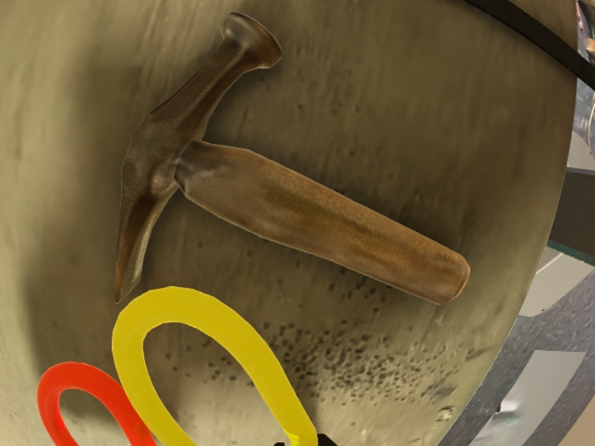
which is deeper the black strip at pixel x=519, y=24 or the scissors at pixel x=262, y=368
Ranking the black strip at pixel x=519, y=24 and the scissors at pixel x=262, y=368 by depth, the farther comes out as the black strip.
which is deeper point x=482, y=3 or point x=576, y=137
Ranking point x=482, y=3 and point x=576, y=137 by depth, the farther comes out as point x=576, y=137.
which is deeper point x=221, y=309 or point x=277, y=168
Ranking point x=221, y=309 and point x=277, y=168 by depth, the farther comes out as point x=277, y=168.
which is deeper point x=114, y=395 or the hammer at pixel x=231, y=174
Ranking point x=114, y=395 and the hammer at pixel x=231, y=174 by depth, the farther comes out as the hammer at pixel x=231, y=174.
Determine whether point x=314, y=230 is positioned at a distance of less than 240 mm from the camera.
yes
